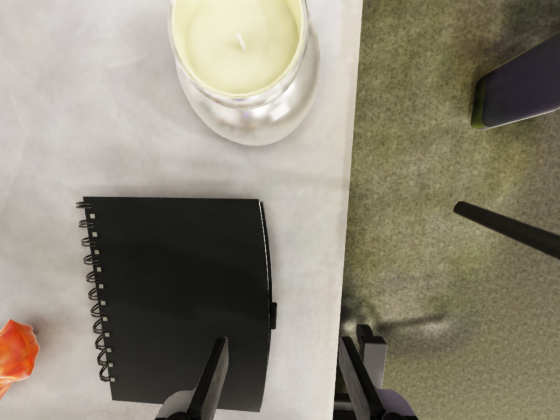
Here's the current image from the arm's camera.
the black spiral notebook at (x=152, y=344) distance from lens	0.14 metres
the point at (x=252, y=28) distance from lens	0.09 metres
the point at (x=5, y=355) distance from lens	0.14 metres
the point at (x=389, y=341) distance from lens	0.64 metres
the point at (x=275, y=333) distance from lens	0.16 metres
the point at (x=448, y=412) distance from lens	0.67 metres
